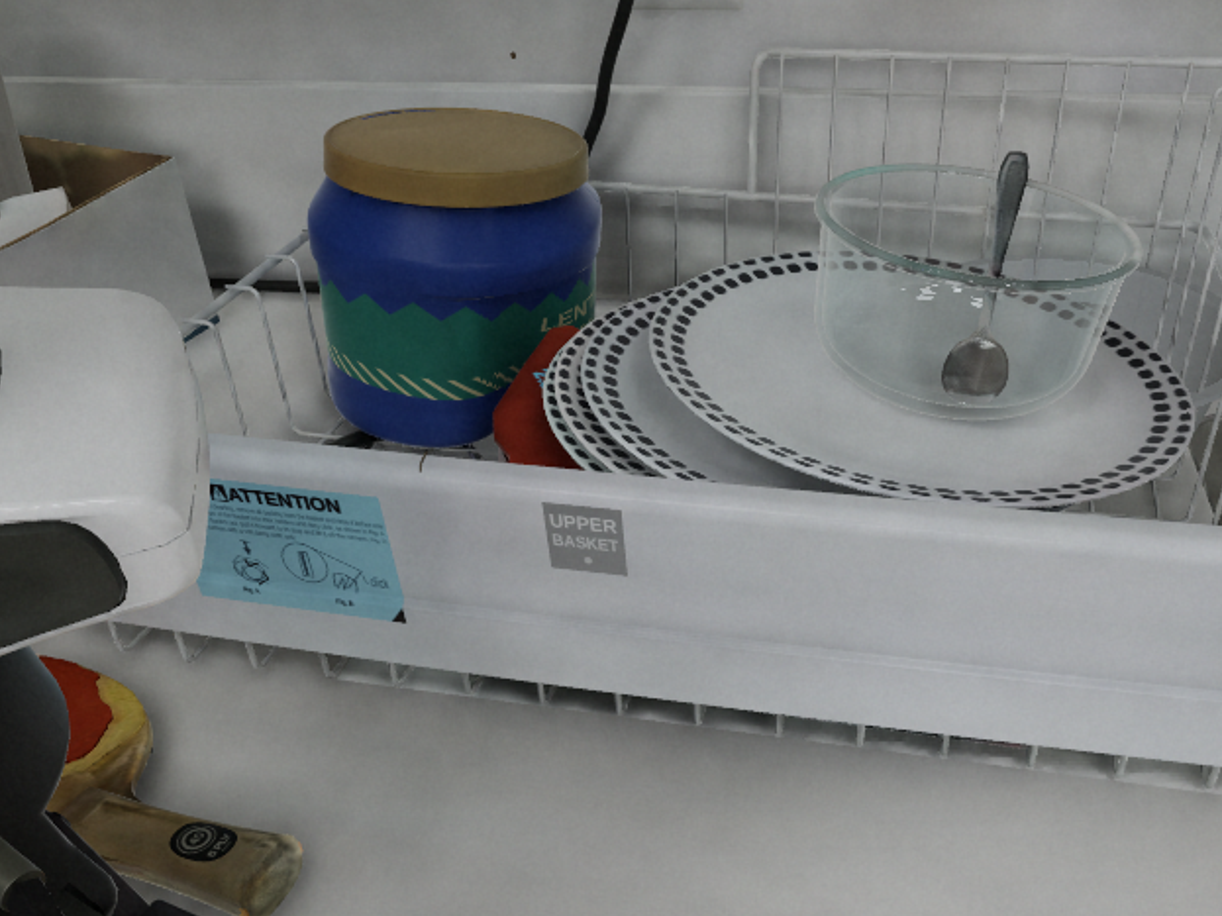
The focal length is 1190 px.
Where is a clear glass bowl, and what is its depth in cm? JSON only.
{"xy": [922, 326], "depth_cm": 52.6}
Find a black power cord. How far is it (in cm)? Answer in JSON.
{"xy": [593, 124], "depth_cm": 78.5}
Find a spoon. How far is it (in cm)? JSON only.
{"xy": [1005, 222], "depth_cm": 60.3}
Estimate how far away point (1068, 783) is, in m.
0.491
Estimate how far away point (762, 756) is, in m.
0.507
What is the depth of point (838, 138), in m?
0.798
